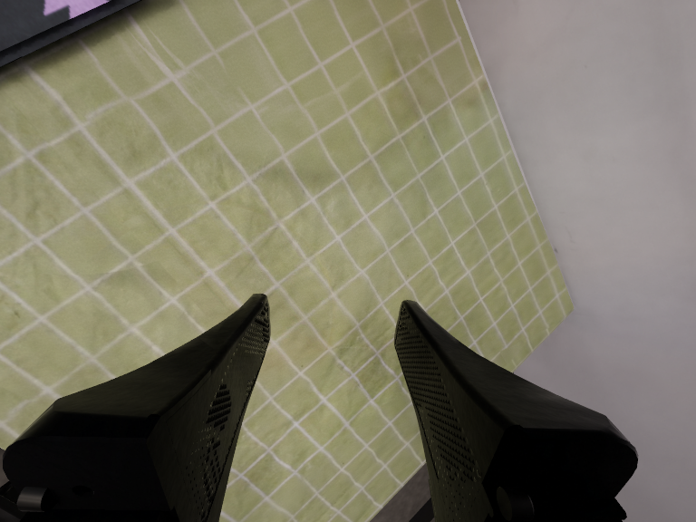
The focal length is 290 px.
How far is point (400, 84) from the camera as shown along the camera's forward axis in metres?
0.299

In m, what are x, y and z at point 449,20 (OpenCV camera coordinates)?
(0.108, -0.256, 0.308)

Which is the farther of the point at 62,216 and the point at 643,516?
the point at 643,516

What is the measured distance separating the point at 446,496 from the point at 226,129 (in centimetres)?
27.8

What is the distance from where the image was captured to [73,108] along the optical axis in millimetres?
205

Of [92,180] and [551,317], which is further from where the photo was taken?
[551,317]

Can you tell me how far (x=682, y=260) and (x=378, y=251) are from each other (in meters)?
0.313

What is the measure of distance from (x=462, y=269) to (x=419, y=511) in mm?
1747

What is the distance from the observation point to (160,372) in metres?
0.062

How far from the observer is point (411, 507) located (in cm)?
149.9

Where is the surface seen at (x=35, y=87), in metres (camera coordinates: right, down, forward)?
(-0.222, -0.124, 0.196)

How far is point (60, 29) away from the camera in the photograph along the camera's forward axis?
0.619ft

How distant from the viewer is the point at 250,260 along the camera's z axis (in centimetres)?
27.1

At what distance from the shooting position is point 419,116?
1.029 ft

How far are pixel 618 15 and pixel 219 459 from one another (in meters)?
0.378

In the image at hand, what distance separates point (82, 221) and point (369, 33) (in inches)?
11.96

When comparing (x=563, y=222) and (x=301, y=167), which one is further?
(x=563, y=222)

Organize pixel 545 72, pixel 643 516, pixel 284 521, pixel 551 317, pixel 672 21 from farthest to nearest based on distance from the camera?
pixel 643 516 → pixel 551 317 → pixel 284 521 → pixel 545 72 → pixel 672 21

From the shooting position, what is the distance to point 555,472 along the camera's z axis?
0.169 ft

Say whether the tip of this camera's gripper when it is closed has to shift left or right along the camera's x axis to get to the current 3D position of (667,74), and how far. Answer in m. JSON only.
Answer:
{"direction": "right", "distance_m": 0.254}

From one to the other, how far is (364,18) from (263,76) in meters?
0.117

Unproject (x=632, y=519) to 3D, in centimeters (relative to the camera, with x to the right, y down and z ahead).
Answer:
(81.1, 73.9, 85.0)

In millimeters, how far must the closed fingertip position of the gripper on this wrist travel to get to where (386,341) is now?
245

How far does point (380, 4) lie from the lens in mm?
278

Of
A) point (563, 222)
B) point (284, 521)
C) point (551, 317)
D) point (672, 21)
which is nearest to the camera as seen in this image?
point (672, 21)

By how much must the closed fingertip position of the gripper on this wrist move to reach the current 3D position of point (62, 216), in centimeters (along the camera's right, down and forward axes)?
(-21.5, -5.7, 9.5)

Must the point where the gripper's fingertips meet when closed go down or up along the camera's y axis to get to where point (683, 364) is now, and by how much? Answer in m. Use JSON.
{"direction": "down", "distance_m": 0.112}
